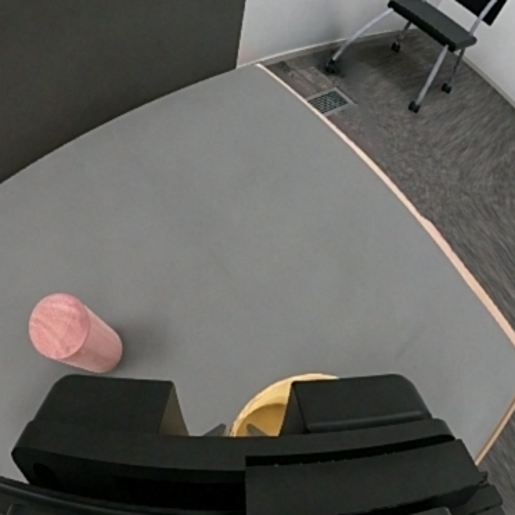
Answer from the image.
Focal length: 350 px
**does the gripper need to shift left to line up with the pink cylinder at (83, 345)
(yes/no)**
Yes

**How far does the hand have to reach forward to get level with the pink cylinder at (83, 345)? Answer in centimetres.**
6.0 centimetres

